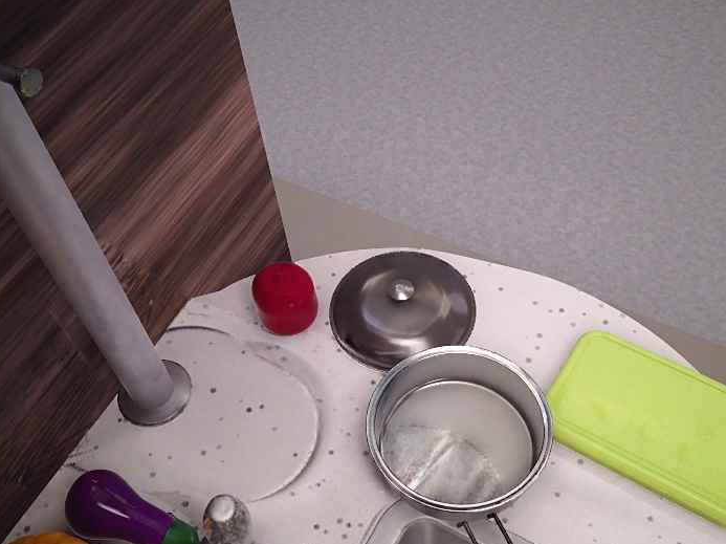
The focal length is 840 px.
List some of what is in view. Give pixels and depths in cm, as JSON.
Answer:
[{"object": "green cutting board", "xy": [691, 413], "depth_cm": 46.9}, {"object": "metal lid", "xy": [382, 308], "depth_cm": 52.4}, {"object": "purple eggplant", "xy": [97, 509], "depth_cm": 44.1}, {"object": "silver pan", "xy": [461, 401], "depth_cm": 49.3}]

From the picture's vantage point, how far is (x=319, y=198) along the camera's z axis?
4.394 ft

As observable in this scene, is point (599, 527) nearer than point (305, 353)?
Yes

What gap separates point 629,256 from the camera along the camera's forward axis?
122.7cm

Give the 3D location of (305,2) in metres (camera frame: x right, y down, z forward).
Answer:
(-0.113, -0.529, 1.648)

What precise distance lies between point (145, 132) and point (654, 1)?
4.500 ft

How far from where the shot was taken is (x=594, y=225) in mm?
1266

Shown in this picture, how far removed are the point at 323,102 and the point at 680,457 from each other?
1.122 metres

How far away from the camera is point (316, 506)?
465 millimetres

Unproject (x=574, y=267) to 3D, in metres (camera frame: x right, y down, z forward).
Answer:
(0.309, -0.006, 1.223)

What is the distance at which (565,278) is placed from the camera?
1.213 metres

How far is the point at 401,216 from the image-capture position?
1306 mm

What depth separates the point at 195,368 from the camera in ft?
1.719

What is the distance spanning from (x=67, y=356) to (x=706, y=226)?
1043mm

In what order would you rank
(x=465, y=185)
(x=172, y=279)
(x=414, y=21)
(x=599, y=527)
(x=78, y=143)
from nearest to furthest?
1. (x=78, y=143)
2. (x=599, y=527)
3. (x=172, y=279)
4. (x=465, y=185)
5. (x=414, y=21)

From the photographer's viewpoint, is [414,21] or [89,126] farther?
[414,21]

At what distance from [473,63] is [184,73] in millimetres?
1114

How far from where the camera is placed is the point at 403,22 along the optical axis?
1.589 meters
